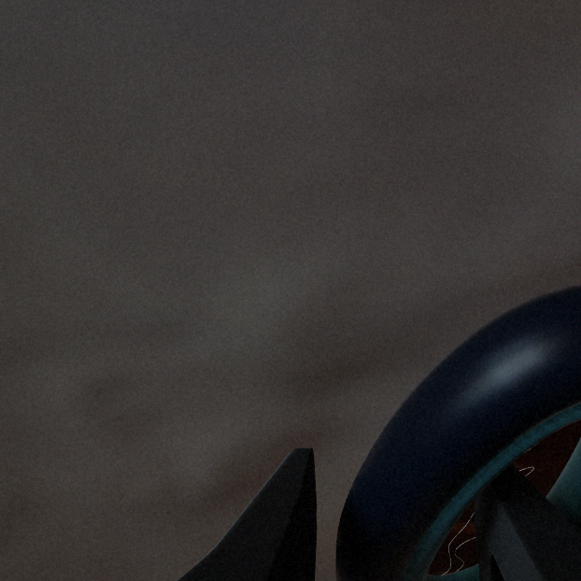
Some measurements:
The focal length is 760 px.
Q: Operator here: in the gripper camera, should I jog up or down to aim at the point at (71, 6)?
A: Up.
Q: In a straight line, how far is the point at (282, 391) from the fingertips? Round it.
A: About 13 inches.
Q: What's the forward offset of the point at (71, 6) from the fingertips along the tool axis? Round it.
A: About 8 inches.
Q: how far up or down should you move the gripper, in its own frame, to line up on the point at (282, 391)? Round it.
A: 7 inches down.
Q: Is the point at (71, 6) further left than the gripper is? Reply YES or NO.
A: YES.
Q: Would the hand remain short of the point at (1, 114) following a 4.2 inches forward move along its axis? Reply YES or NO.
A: YES.
